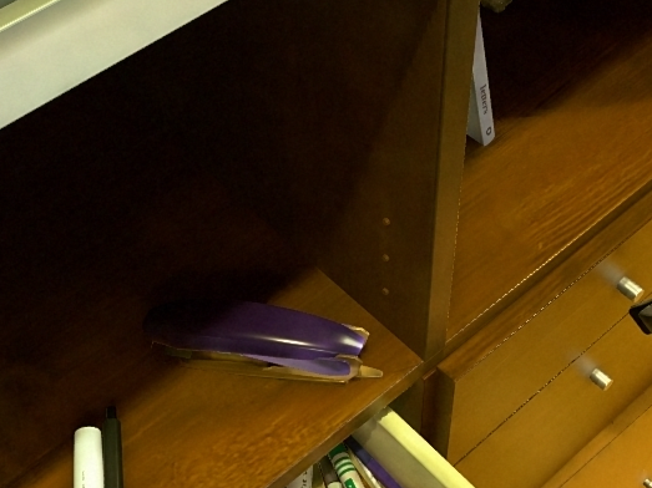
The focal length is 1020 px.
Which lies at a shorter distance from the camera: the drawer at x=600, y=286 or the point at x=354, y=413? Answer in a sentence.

In the comparison between the drawer at x=600, y=286 and the point at x=354, y=413, the closer to the camera is the point at x=354, y=413.

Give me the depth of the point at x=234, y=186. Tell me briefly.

The point at x=234, y=186 is at a depth of 695 mm.

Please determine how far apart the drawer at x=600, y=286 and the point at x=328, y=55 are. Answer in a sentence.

The distance from the drawer at x=600, y=286 to the point at x=328, y=55 is 303 mm.

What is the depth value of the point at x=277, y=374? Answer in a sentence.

Seen from the camera, the point at x=277, y=374 lies at a depth of 610 mm.

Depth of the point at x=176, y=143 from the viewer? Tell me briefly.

The point at x=176, y=143 sits 738 mm from the camera.

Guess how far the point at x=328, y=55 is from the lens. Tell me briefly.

The point at x=328, y=55 is at a depth of 502 mm.

